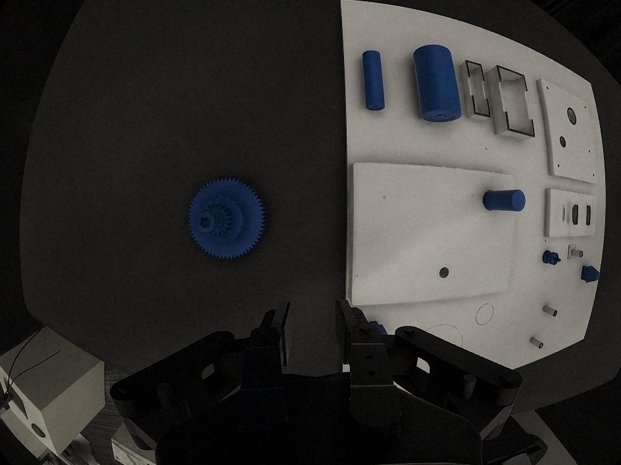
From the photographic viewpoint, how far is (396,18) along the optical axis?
179 millimetres

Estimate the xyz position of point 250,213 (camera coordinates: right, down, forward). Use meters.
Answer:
(-0.044, -0.014, 0.193)

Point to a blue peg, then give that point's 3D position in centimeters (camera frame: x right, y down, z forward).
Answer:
[501,203], at (14.2, -2.1, 16.0)

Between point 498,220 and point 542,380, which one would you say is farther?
point 542,380

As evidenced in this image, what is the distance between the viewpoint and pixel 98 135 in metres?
0.19

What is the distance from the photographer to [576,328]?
217 mm

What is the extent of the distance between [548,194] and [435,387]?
0.815 ft

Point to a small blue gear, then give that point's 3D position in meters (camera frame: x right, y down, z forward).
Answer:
[224, 226], at (-0.058, -0.004, 0.173)

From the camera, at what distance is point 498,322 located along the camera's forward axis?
21.0cm

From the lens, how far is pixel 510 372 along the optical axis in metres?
0.06

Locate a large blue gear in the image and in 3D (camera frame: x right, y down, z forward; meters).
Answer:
(235, 195), at (-0.056, -0.028, 0.192)

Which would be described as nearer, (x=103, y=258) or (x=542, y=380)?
(x=103, y=258)

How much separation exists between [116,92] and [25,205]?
206 millimetres

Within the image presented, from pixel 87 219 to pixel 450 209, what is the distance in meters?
0.34

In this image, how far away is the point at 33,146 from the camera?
0.19 metres

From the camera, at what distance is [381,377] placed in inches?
2.58

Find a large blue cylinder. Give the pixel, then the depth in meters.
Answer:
(431, 62), 0.156 meters

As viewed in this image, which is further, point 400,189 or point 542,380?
point 542,380

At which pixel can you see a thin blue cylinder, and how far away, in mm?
[374,73], 171 mm

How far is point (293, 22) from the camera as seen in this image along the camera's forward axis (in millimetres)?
185

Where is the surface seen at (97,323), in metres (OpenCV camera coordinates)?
(-0.236, 0.101, 0.214)

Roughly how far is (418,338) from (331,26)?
247 mm
